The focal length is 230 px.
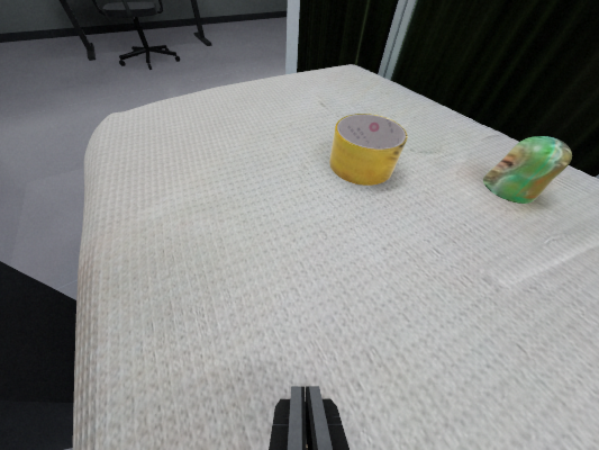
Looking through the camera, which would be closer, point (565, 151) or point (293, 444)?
point (293, 444)

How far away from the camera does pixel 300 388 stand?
0.109m

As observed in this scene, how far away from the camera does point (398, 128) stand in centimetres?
28.6

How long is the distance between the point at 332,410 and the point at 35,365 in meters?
0.355

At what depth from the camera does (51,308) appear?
0.986 feet

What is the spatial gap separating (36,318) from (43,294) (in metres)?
0.036

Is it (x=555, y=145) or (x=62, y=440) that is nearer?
(x=555, y=145)

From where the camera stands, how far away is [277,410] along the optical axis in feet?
0.332

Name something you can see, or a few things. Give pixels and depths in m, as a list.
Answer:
- yellow tape roll (377,142): 0.322 m

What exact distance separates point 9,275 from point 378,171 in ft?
1.477

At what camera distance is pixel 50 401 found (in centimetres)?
25.6

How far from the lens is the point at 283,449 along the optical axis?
3.25 inches

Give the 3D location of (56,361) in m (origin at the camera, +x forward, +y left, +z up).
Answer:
(0.282, 0.301, -0.169)

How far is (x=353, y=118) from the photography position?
30.2 cm

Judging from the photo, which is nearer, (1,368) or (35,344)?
(1,368)

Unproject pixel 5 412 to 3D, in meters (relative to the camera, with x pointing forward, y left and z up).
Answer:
(0.229, 0.297, -0.189)

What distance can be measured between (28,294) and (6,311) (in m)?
0.036

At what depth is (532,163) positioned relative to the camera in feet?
0.814
